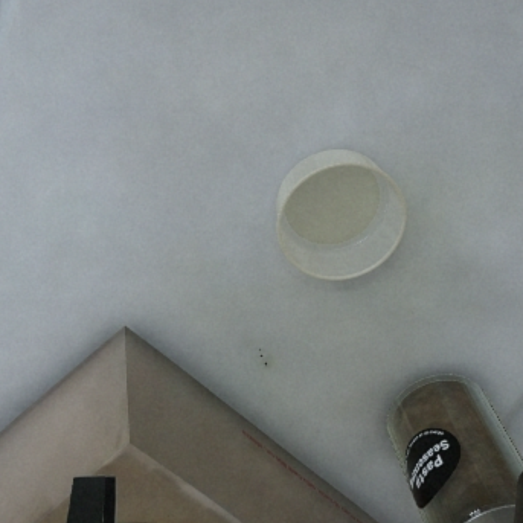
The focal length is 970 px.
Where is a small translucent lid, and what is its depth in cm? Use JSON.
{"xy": [349, 206], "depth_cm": 35.3}
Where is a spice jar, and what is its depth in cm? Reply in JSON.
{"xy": [442, 421], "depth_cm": 36.5}
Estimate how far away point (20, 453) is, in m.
0.370
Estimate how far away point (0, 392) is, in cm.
38.8
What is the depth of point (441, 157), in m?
0.345
